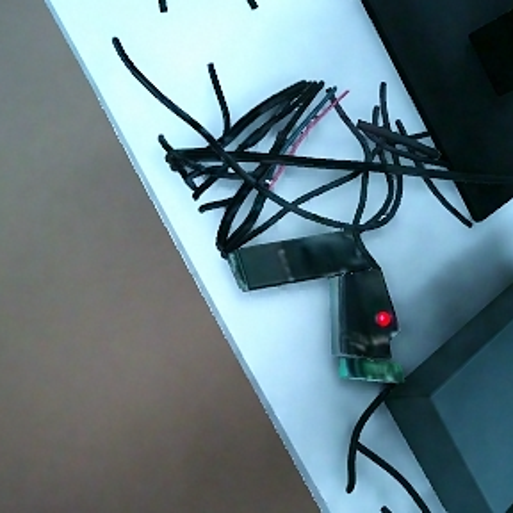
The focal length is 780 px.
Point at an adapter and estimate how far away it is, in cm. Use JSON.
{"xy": [341, 259], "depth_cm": 55.3}
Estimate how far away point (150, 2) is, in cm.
52.4
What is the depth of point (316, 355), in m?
0.544
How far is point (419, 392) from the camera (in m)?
0.536
